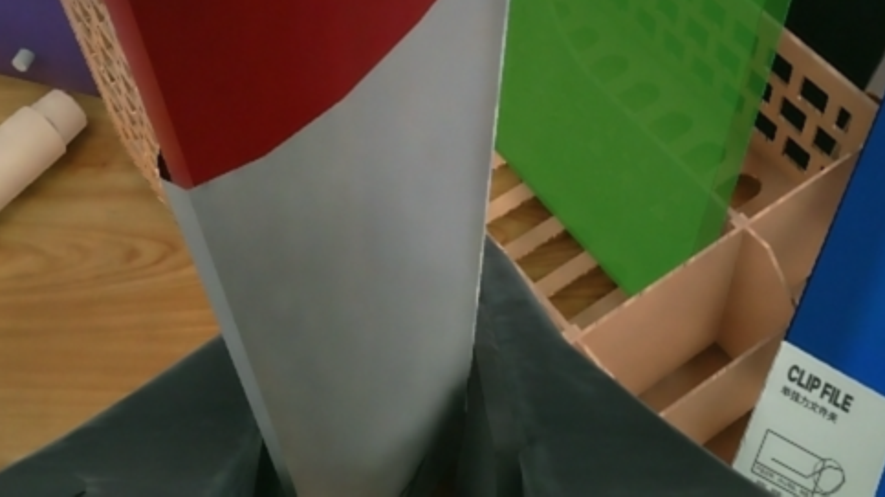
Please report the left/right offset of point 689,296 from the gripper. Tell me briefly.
10.0 cm to the right, approximately.
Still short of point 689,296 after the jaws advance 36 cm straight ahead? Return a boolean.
false
